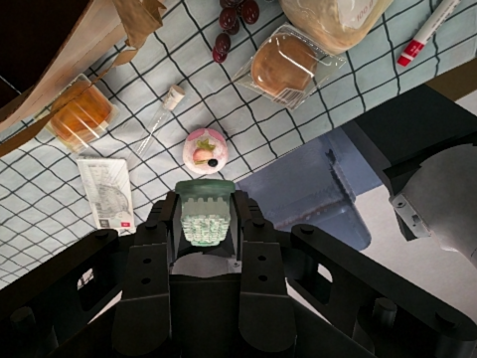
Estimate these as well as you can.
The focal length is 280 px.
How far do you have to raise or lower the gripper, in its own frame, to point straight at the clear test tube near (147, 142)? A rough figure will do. down: 2 centimeters
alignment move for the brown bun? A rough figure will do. right: 8 centimeters, then up: 8 centimeters
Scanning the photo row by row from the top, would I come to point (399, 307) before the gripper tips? no
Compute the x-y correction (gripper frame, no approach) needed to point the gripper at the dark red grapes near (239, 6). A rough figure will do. right: 4 centimeters, then up: 14 centimeters
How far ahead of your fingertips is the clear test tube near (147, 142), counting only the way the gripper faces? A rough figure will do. 27 centimeters
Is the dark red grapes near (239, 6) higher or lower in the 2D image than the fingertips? higher
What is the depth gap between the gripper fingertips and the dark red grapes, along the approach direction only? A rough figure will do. 21 centimeters
